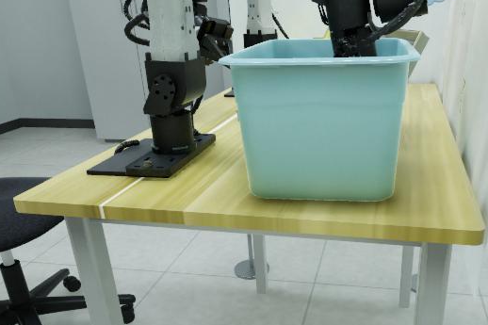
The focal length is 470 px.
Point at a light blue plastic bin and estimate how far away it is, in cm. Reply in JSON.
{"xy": [355, 109], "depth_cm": 51.8}
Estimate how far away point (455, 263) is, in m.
1.876
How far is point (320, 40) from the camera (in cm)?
76.7
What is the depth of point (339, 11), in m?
0.583
